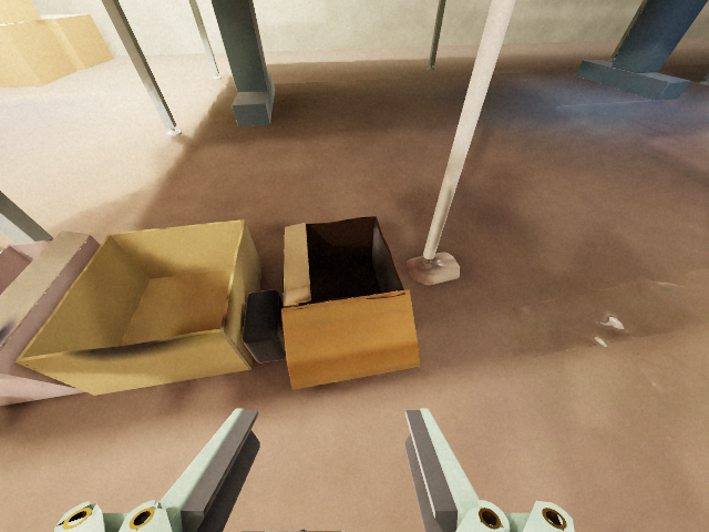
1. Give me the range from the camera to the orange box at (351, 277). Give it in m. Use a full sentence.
The image puts the orange box at (351, 277) at a depth of 0.783 m.
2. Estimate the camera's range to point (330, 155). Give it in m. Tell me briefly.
The camera sees point (330, 155) at a depth of 1.358 m.
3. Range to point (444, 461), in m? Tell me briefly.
Looking through the camera, point (444, 461) is about 0.103 m away.
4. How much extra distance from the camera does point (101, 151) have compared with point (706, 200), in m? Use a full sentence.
The distance from the camera to point (101, 151) exceeds that to point (706, 200) by 0.332 m.
